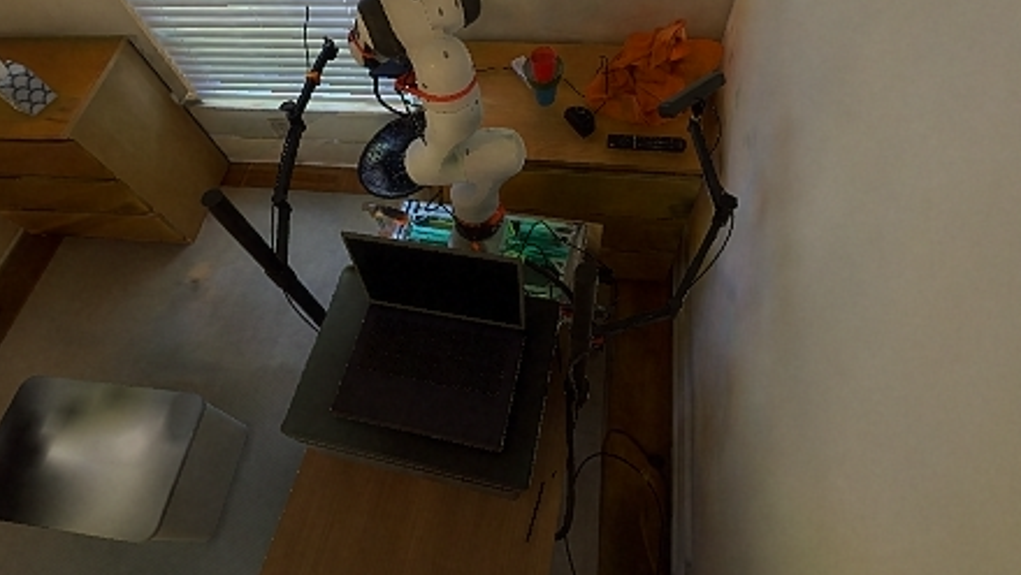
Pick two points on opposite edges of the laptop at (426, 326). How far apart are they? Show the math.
Actual span ≈ 37.3 cm
Edges: (410, 433), (439, 246)
Apparent span = √((439 - 410)² + (433 - 246)²) = 189 px
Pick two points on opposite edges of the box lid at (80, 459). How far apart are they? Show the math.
Actual span ≈ 42.7 cm
Edges: (69, 530), (92, 383)
Apparent span = √((92 - 69)² + (530 - 383)²) = 149 px
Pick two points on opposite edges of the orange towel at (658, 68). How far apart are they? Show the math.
Actual span ≈ 29.7 cm
Edges: (616, 120), (686, 35)
Apparent span = √((686 - 616)² + (120 - 35)²) = 110 px
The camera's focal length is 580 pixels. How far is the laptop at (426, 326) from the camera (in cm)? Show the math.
Depth = focal length · actual span / apparent span = 580 · 37.3 / 189 = 114.5 cm
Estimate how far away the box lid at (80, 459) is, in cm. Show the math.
Depth = focal length · actual span / apparent span = 580 · 42.7 / 149 = 166.2 cm
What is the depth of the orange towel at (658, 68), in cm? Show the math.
Depth = focal length · actual span / apparent span = 580 · 29.7 / 110 = 156.6 cm
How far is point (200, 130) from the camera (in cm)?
255.1
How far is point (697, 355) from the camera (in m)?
1.780
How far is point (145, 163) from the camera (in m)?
2.239
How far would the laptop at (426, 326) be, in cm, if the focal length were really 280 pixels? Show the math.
Depth = focal length · actual span / apparent span = 280 · 37.3 / 189 = 55.3 cm
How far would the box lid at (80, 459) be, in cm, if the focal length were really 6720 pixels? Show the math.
Depth = focal length · actual span / apparent span = 6720 · 42.7 / 149 = 1925.8 cm
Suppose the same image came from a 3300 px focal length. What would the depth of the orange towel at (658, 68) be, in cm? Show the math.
Depth = focal length · actual span / apparent span = 3300 · 29.7 / 110 = 891.0 cm
